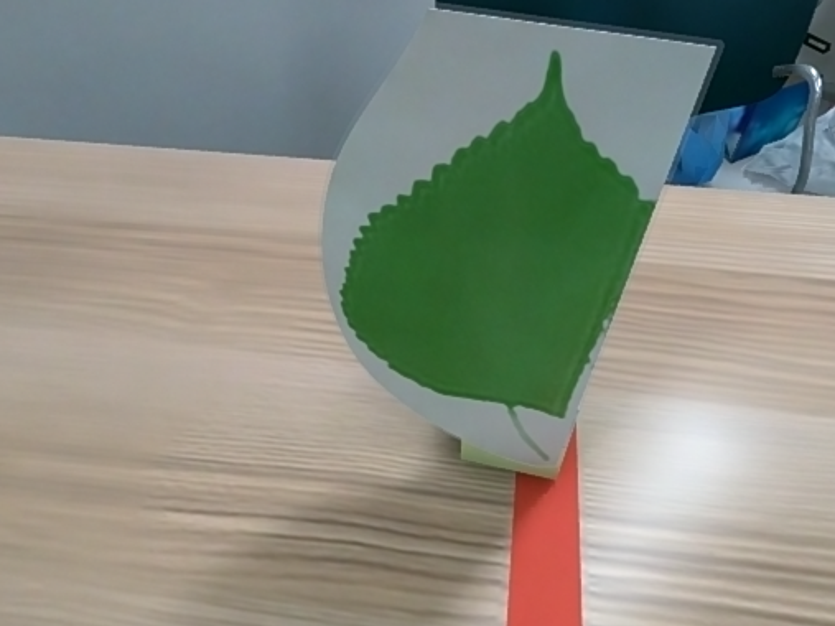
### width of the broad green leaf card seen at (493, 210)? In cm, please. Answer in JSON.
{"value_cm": 6.0}

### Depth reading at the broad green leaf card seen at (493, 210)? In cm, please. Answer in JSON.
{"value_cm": 9.8}

